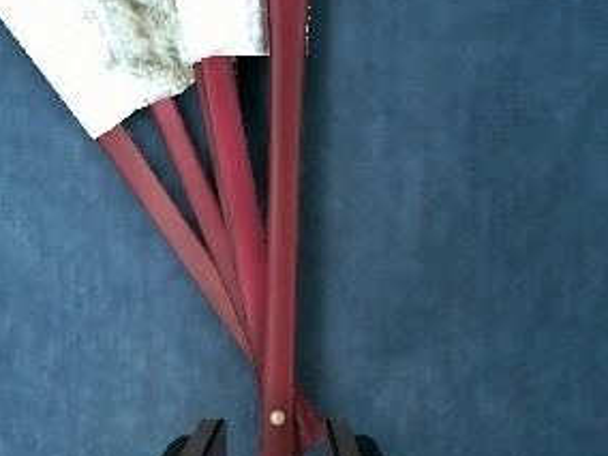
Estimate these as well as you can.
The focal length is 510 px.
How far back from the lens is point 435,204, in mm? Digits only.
177
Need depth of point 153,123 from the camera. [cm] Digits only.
18.8
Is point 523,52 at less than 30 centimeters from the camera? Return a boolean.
True
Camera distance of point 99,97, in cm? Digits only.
18.4
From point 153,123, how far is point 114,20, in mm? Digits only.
36
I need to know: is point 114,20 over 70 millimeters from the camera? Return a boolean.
True
